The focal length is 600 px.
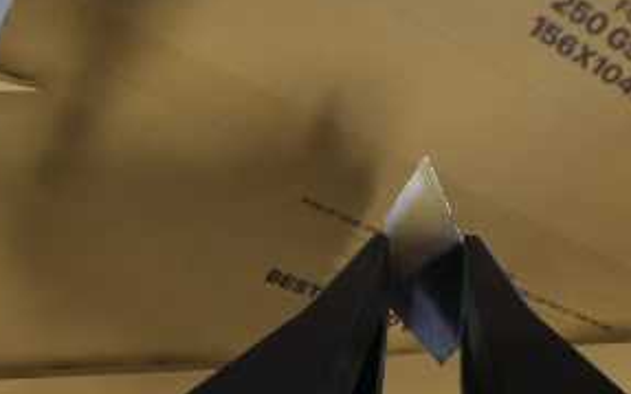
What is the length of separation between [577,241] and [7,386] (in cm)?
18.7

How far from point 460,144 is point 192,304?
3.92 inches

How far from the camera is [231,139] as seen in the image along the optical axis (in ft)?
0.548

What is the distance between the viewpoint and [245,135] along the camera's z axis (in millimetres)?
166

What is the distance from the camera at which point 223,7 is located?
0.476 ft

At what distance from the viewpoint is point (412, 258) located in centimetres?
11.0

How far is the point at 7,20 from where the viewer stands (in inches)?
6.08

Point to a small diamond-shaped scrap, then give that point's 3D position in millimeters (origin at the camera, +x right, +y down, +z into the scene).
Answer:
(436, 287), at (23, 17, 111)

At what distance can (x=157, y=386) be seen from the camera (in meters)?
0.222

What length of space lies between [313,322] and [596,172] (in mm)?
120

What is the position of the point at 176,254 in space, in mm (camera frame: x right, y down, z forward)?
(-38, 16, 193)

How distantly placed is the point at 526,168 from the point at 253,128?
0.251ft

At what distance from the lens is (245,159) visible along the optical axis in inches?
6.71

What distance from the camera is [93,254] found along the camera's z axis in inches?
7.77

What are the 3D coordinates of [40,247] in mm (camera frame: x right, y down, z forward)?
(-75, 13, 198)
